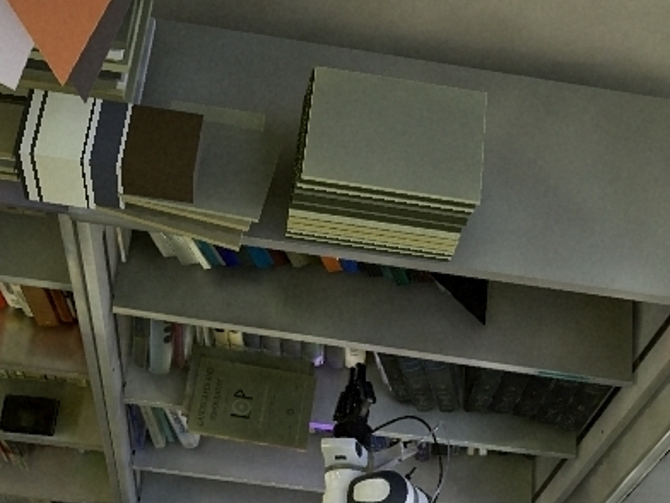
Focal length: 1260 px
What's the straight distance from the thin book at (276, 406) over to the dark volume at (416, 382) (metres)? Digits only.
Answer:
0.29
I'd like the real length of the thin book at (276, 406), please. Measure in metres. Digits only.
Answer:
0.23
